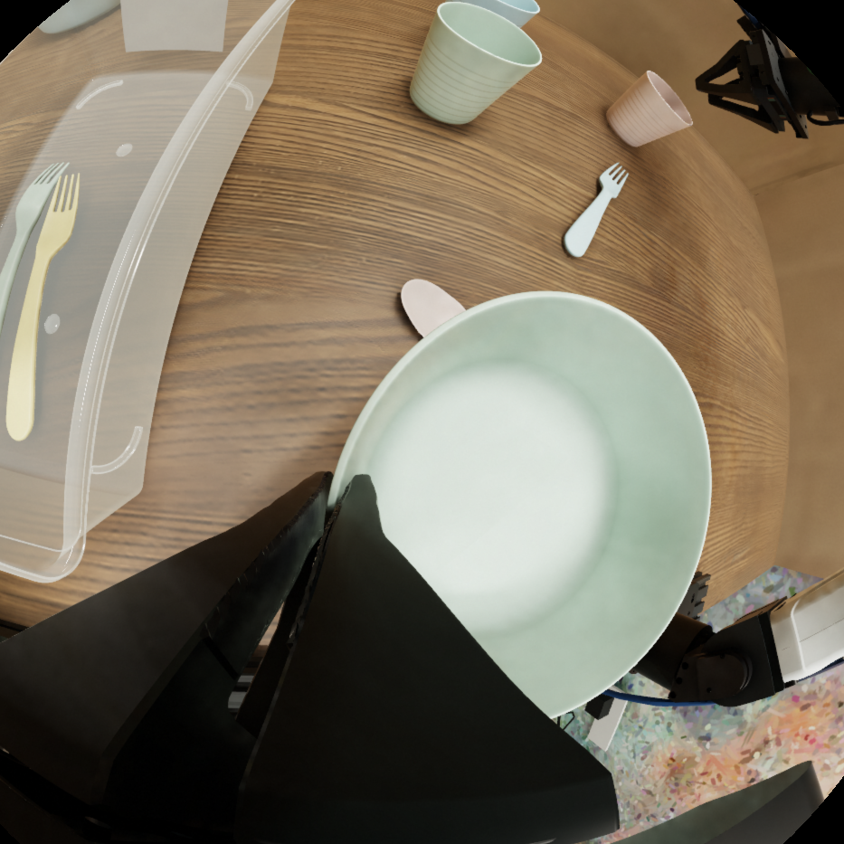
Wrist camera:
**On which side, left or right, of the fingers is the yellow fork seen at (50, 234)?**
left

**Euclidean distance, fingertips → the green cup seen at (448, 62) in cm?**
25.9

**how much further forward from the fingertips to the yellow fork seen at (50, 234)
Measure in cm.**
10.6

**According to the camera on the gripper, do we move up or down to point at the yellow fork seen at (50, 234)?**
up

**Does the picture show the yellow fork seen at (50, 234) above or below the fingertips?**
above

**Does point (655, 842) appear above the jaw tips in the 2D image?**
no

